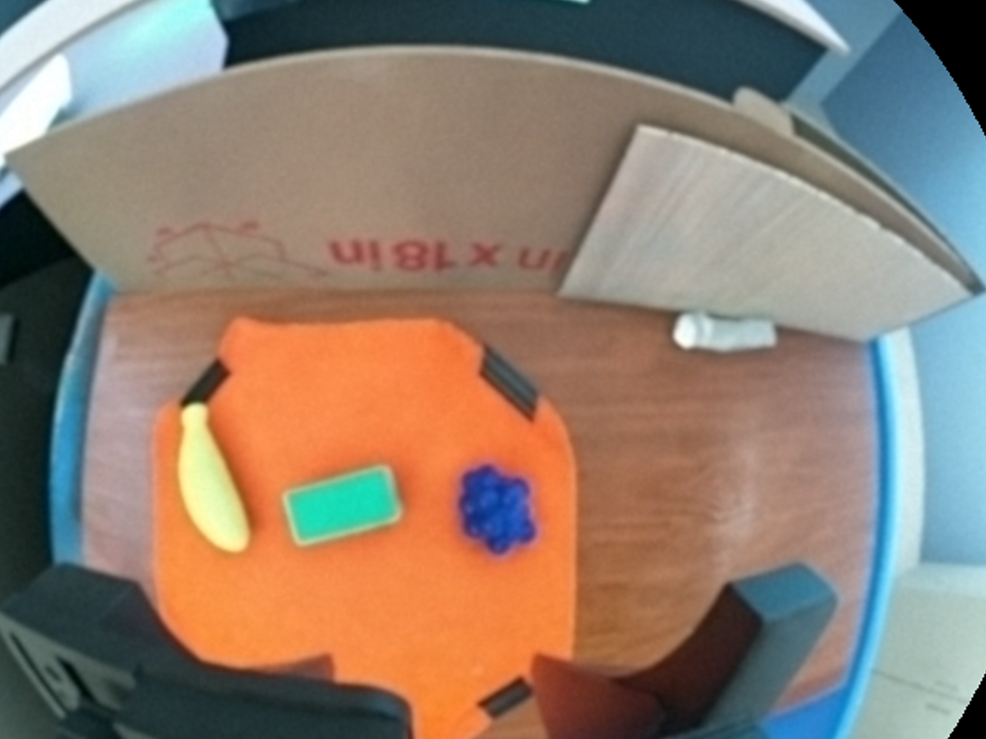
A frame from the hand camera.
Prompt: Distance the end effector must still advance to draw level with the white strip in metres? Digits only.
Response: 0.171

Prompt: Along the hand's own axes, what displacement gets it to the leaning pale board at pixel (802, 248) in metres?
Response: right by 0.233 / up by 0.177 / forward by 0.092

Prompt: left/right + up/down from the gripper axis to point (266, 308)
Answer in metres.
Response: left by 0.120 / up by 0.123

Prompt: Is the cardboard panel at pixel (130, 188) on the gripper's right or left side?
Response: left

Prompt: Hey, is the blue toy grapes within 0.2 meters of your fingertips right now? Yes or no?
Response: yes

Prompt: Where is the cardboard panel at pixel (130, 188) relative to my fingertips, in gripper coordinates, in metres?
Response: left by 0.171 / up by 0.203 / forward by 0.093

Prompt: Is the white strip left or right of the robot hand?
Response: right

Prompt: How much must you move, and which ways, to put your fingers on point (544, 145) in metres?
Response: right by 0.051 / up by 0.200 / forward by 0.080

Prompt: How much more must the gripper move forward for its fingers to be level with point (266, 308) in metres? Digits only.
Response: 0.184

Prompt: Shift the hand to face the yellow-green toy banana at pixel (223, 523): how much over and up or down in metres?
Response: left by 0.125 / up by 0.004

